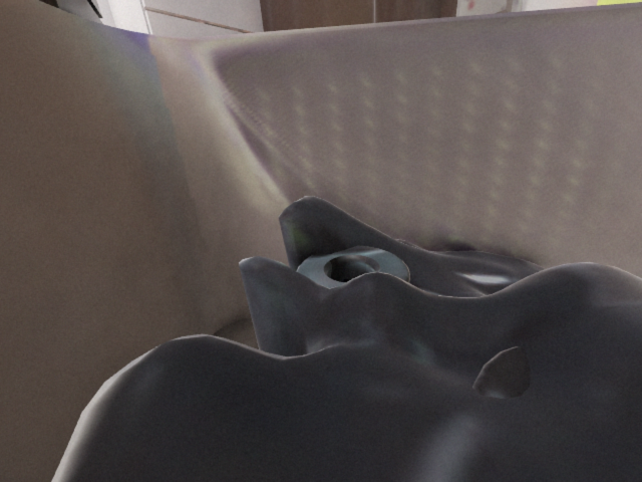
Of the two, point 264,201 and point 409,79, which is closest to the camera?
Point 409,79
Based on this photo, what's the distance between point 386,95 and point 264,201?
7.9 centimeters
Check: point 603,168 nearer than 8 centimeters to camera? (Y/N)
N
Report the point-to-point distance between point 222,405 and point 603,168.
17.5 centimeters
I want the one farther from the camera, point 499,161 or point 222,405.
Point 499,161
